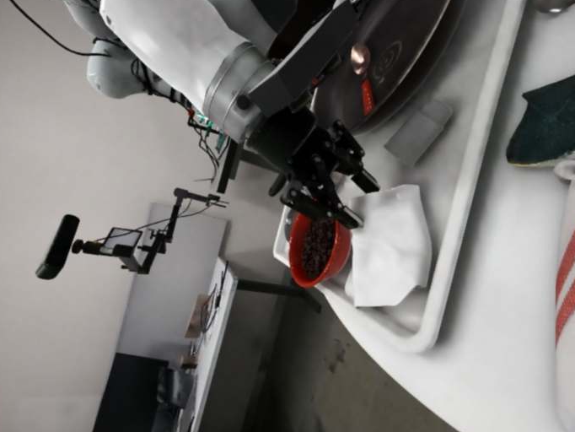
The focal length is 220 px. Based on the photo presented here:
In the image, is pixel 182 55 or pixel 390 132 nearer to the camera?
pixel 182 55

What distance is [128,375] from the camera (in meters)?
1.44

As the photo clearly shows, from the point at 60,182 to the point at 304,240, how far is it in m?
1.82

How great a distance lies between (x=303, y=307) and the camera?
1.80 meters

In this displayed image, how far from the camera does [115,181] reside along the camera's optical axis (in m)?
1.54

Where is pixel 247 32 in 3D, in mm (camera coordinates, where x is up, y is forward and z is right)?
(211, 265, -47)

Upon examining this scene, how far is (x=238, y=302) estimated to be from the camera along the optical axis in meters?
1.94

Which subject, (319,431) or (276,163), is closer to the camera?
(276,163)

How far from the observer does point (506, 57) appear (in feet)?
0.69

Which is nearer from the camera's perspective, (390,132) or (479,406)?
(479,406)

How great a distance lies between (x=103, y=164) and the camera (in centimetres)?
151.0

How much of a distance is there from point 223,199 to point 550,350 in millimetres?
1821

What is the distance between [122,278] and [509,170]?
2.06 meters

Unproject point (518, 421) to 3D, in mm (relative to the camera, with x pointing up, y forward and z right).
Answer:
(-152, 160, 170)

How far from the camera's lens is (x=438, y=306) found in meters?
0.20

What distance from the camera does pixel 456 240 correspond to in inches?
8.05

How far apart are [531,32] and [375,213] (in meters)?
0.22
